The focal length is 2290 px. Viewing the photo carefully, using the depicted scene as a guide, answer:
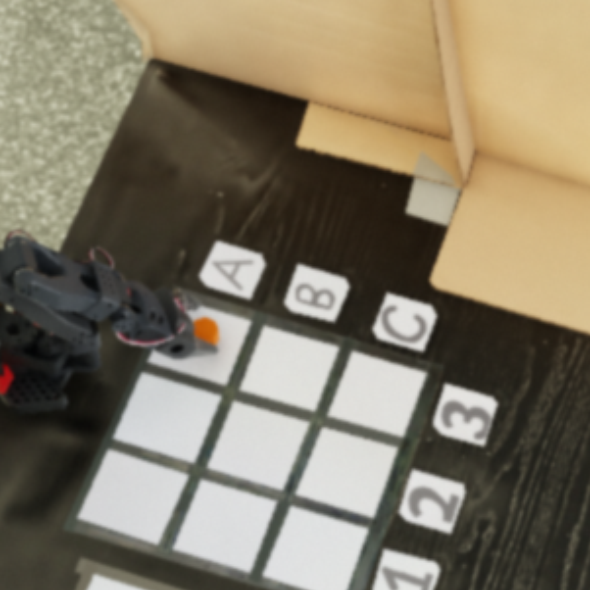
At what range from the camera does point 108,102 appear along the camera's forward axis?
360.4 centimetres

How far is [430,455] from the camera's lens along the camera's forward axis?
240.9cm

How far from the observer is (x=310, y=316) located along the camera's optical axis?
2507mm

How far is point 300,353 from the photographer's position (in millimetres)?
2480

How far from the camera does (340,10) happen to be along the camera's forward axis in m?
2.525

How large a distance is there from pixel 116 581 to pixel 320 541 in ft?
0.694

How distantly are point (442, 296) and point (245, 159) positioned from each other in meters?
0.289

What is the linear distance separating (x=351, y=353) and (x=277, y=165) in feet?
0.879

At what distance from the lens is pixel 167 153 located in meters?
2.632

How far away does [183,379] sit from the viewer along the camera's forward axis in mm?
2464

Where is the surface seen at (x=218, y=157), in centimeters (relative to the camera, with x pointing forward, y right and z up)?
(262.9, -8.7, 15.7)

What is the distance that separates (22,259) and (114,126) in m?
1.363

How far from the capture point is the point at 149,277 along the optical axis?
8.326 ft

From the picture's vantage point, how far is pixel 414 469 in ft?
7.874

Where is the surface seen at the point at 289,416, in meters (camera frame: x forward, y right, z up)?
(2.437, -0.006, -0.129)

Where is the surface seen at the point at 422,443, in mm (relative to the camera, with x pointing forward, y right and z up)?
(2417, 135, -158)
